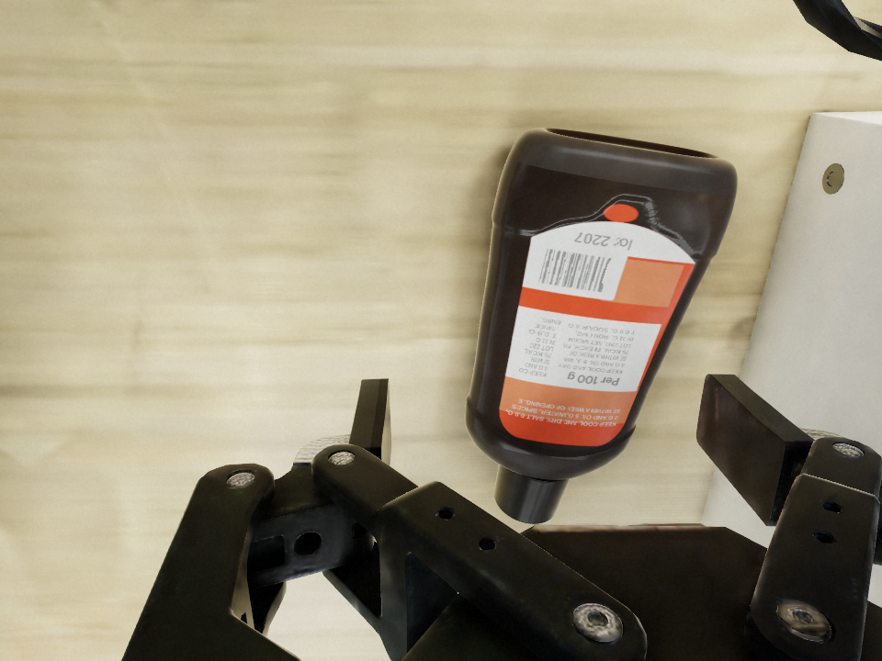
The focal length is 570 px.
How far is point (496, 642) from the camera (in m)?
0.075
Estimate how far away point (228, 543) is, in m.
0.090
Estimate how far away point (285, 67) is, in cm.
19.2
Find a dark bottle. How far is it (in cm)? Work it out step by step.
Location: (638, 243)
Endpoints: (485, 288), (678, 326)
Size in pixels = √((678 - 485)² + (326 - 288)²) = 197 px
Physical size ≈ 7.2 cm
Depth = focal length × physical size / size in pixels = 570 × 7.2 / 197 = 20.8 cm
